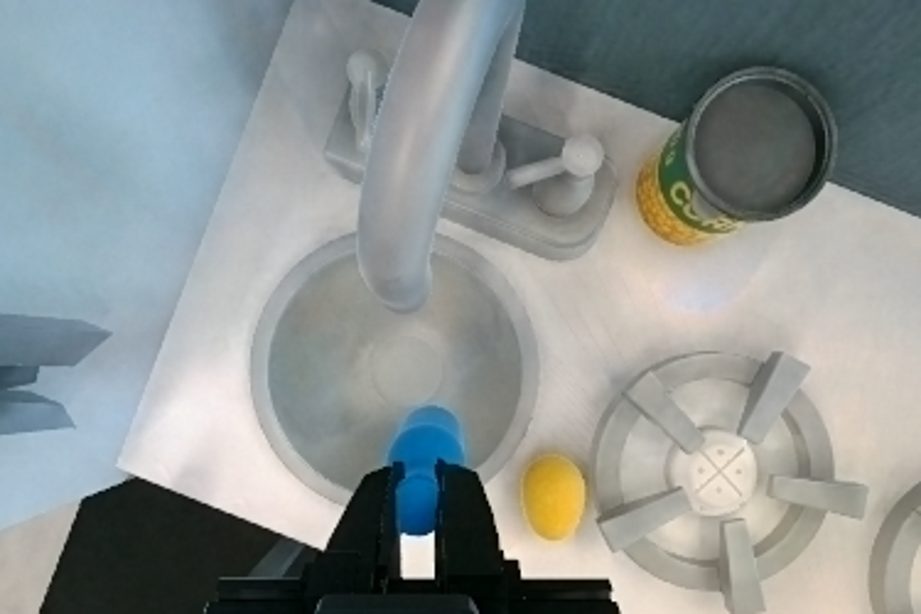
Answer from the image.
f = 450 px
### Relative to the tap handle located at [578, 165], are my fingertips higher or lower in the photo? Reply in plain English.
The fingertips are lower in the photo.

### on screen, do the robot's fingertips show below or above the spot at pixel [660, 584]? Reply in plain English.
In the 2D image, the robot's fingertips are above the spot at pixel [660, 584].

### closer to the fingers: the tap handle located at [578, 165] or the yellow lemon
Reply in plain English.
Looks like the yellow lemon.

